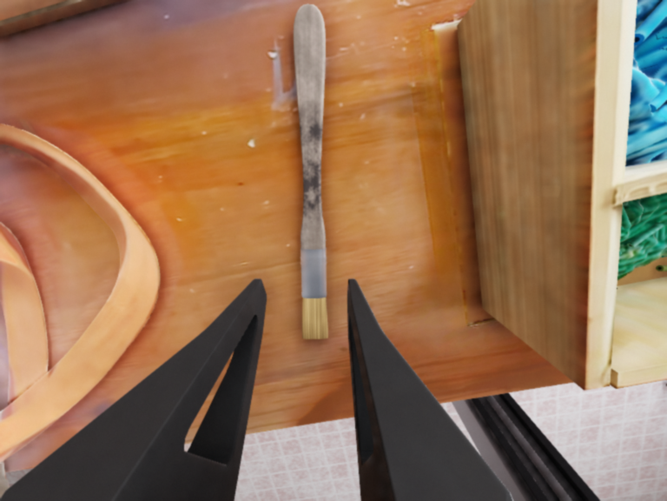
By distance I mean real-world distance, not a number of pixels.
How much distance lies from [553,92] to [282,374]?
6.84 inches

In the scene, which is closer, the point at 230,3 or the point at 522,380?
the point at 230,3

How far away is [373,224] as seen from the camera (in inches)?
4.93

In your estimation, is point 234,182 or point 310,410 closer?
point 234,182

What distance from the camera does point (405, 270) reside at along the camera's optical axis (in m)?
0.131

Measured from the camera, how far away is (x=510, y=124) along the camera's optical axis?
0.086m

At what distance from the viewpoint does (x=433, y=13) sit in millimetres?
103

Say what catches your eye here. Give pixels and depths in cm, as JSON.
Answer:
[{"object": "small brush", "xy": [313, 263], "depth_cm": 12.3}]

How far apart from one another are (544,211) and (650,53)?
0.048m

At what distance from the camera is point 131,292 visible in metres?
0.131

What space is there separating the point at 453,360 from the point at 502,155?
0.116m

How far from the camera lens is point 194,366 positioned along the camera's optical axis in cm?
6.1

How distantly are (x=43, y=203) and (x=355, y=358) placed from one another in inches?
6.86

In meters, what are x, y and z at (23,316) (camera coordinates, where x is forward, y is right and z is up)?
(0.135, -0.175, -0.037)

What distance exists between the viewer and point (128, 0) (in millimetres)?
102

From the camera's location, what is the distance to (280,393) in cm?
15.2

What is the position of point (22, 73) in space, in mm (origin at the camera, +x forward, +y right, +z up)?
(109, -142, 81)

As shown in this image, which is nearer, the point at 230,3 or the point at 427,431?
the point at 427,431
